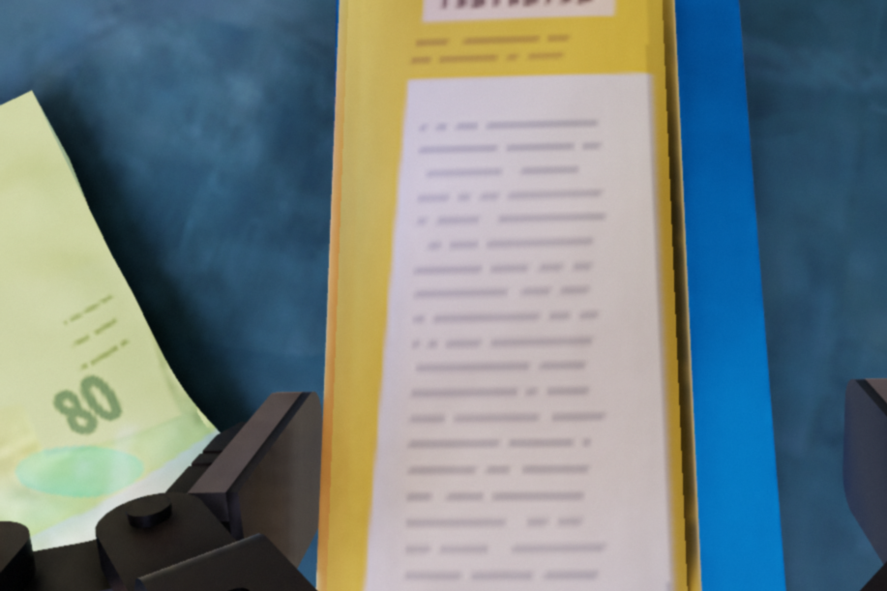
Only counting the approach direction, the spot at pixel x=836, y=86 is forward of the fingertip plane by 0.11 m.
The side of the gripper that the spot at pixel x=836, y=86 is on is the right.
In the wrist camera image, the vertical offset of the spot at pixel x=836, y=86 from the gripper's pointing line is 0.05 m up.
